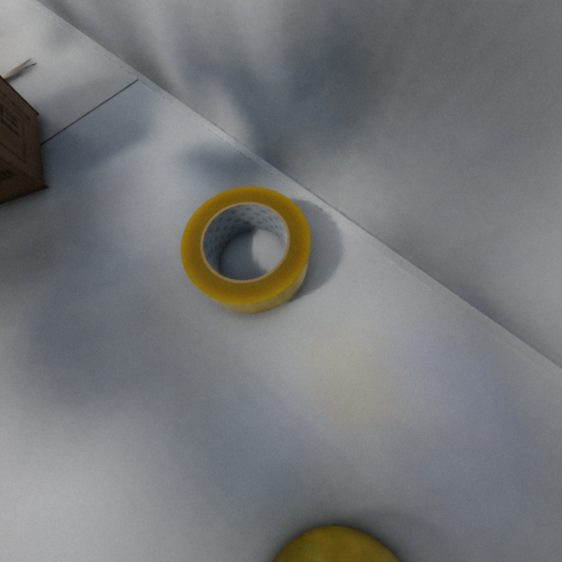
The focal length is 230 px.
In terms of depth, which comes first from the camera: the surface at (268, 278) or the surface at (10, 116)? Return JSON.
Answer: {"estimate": "surface at (268, 278)"}
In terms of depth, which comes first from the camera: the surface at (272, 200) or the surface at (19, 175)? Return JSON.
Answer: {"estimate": "surface at (272, 200)"}
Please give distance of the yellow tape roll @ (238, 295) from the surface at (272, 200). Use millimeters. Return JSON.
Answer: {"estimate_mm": 97}
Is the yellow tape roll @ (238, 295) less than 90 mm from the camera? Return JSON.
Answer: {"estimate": false}
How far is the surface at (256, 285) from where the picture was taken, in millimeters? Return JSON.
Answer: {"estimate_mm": 192}
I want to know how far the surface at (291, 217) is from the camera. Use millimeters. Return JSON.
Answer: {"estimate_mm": 211}
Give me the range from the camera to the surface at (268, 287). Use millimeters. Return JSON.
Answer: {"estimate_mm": 191}
